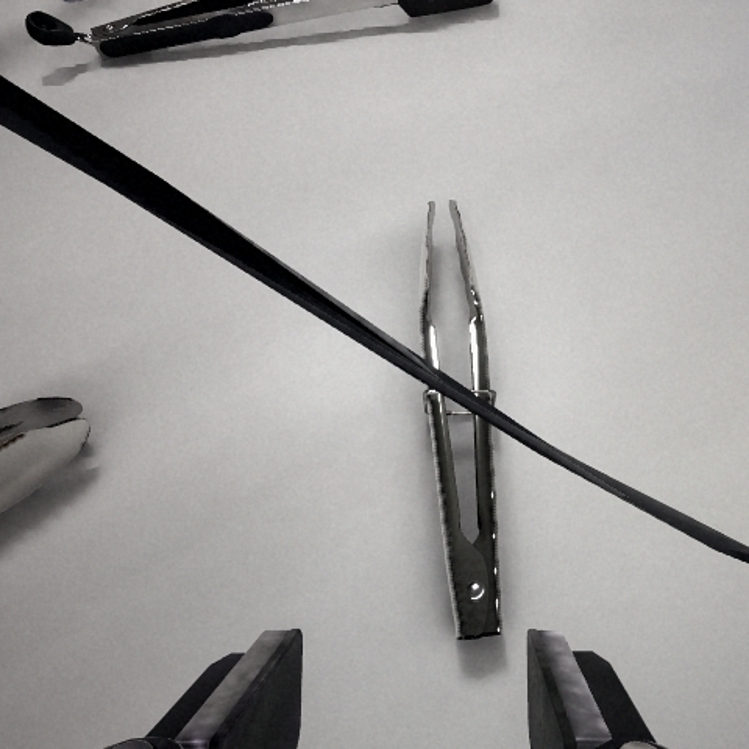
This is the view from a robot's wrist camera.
Which direction and how far sideways to align the fingertips with the surface at (x=476, y=303)?
Roughly 0.7 in to the right for the surface at (x=476, y=303).
Is the fingertip distance to the surface at (x=67, y=426) shorter than 3.5 in? Reply YES or NO.
NO
Along the approach vector, what's the offset from the TCP to the surface at (x=476, y=303)?
About 5.0 in along the axis.
